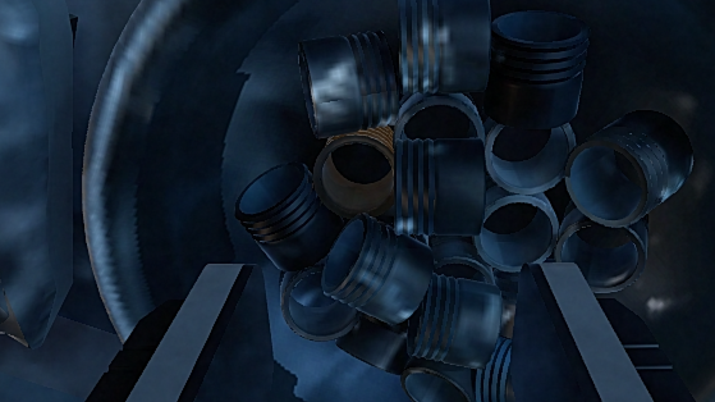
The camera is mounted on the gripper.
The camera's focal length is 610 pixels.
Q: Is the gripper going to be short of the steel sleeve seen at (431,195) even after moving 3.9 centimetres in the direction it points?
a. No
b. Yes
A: b
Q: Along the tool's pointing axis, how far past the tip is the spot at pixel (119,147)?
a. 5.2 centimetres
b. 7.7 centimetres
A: b
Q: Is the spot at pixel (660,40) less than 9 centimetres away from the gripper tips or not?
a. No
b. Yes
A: a
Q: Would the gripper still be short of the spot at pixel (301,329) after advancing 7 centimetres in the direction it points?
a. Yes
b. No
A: a
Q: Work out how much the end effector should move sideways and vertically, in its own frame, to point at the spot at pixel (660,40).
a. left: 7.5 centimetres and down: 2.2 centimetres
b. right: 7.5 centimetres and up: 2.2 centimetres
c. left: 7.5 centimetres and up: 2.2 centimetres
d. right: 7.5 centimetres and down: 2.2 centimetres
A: b
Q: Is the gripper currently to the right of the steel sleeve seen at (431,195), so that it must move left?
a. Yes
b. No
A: b
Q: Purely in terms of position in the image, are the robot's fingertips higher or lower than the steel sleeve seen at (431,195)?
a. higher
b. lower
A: b
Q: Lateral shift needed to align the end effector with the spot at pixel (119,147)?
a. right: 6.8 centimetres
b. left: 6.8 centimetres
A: b
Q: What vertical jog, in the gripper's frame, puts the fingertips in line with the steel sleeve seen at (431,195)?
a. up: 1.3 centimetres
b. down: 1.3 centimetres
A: b
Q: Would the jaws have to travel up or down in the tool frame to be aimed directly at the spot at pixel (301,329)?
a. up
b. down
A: b
